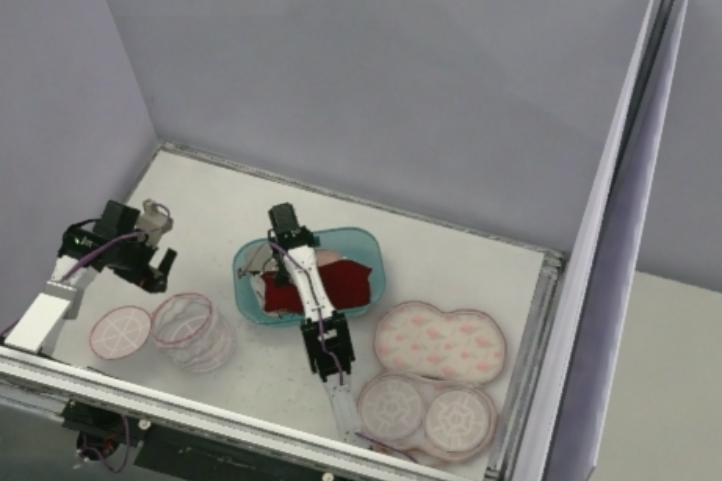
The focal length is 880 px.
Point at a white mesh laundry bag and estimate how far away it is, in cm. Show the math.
Position in the image: (190, 347)
Endpoints: (100, 319), (234, 337)
Span in the image = sqrt((234 - 100)**2 + (337 - 319)**2) = 135 px
Real span ~ 31.2 cm
Depth = focal length * real span / span in the image = 880 * 31.2 / 135 = 203.4 cm
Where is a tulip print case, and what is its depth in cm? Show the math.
Position in the image: (415, 353)
Endpoints: (373, 376), (486, 393)
Span in the image = sqrt((486 - 373)**2 + (393 - 376)**2) = 114 px
Real span ~ 27.5 cm
Depth = focal length * real span / span in the image = 880 * 27.5 / 114 = 212.3 cm
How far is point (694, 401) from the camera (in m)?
2.139
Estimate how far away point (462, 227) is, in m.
2.415
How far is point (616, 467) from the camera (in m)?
2.031
